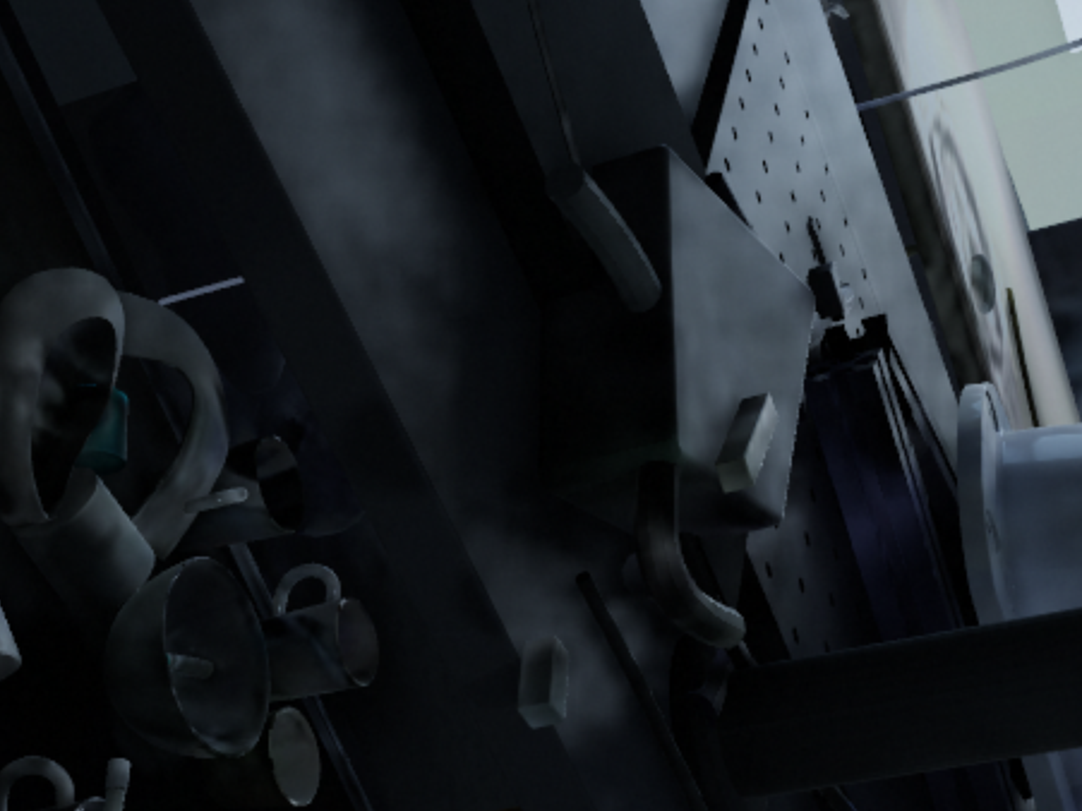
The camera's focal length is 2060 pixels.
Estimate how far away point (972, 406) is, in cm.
77.3
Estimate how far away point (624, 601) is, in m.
0.519
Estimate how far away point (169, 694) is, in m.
1.736
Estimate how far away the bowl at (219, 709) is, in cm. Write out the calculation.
Actual span ≈ 17.0 cm
Edges: (187, 559), (187, 755)
Span in pixels = 755 - 559 = 196 px
Distance = focal length × actual span / span in pixels = 2060 × 17.0 / 196 = 178.7 cm
